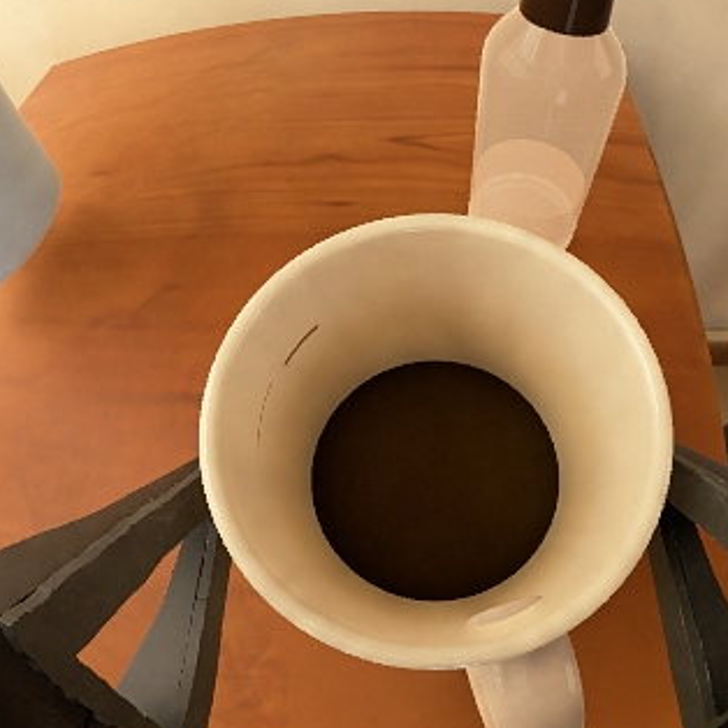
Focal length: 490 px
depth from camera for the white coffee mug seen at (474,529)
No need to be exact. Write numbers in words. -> thirteen centimetres
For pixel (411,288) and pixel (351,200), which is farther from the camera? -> pixel (351,200)
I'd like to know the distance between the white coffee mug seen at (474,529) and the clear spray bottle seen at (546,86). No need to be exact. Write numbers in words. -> thirteen centimetres
